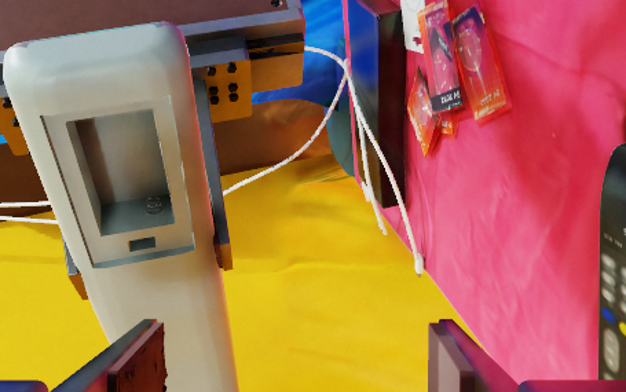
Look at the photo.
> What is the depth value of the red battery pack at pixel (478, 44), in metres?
0.390 metres
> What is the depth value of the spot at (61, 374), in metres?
0.564 metres
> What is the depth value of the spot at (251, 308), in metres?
0.613 metres
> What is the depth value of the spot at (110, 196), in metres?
0.232 metres
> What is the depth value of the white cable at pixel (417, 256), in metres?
0.565 metres
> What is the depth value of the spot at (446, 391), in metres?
0.157 metres
